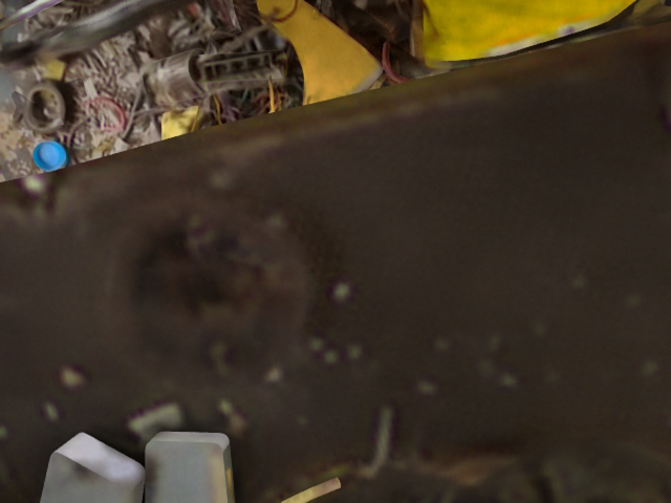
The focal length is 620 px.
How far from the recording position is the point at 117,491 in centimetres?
12.0

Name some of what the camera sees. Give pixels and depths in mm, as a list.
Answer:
- long rod (18, 17): 529 mm

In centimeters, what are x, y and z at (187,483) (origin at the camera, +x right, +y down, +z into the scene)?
(-2.9, 4.6, 12.4)

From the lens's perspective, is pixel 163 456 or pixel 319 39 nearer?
pixel 163 456

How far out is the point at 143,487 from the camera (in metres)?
0.130

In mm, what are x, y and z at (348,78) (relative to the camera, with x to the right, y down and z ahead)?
(11, -152, 546)

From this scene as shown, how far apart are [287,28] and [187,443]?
0.505 m

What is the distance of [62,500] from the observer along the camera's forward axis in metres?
0.122

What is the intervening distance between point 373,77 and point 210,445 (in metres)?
0.450

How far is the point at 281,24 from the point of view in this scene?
56.9 cm

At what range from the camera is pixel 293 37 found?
22.37 inches

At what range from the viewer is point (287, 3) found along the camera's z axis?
1.808 ft

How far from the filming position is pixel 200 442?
123 mm

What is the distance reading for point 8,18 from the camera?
0.530 m

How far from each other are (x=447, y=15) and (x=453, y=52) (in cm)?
3.2

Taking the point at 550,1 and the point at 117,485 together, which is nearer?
the point at 117,485

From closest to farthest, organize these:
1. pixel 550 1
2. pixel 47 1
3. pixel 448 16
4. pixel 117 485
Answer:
pixel 117 485, pixel 550 1, pixel 448 16, pixel 47 1
